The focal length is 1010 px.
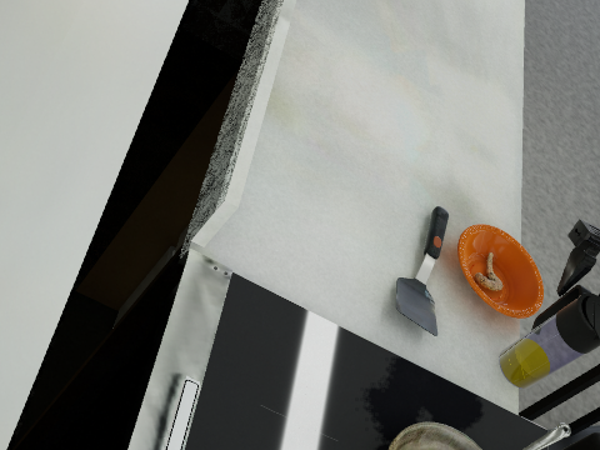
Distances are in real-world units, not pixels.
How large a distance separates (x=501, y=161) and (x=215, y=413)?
33.21 inches

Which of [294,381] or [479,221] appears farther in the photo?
[479,221]

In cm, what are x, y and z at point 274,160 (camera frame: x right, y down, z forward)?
(-3.9, -9.7, 151.6)

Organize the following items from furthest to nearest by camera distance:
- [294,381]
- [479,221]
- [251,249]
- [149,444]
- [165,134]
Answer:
[165,134] → [479,221] → [251,249] → [294,381] → [149,444]

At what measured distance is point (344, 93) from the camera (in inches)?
66.78

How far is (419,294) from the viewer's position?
1.517 m

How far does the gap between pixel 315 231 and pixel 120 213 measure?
98.4 centimetres

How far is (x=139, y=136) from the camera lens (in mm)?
2519

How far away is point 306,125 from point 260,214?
0.224 m

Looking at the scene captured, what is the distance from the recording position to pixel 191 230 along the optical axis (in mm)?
1402

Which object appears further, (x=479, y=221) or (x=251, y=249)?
(x=479, y=221)

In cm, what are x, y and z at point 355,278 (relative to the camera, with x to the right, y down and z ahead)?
(8.1, 7.8, 147.1)

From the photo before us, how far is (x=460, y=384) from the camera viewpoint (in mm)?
1465

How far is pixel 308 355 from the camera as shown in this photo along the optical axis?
134.1cm

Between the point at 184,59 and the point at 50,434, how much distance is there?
1.320 metres

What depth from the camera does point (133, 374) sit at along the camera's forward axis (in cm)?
137.3

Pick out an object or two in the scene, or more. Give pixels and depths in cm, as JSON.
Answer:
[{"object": "lidded liquid container", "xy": [515, 360], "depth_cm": 149.8}, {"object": "dark utensil", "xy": [406, 300], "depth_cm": 147.2}, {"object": "orange bowl", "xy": [516, 288], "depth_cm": 163.1}]

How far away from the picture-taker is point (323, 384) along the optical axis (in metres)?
1.327
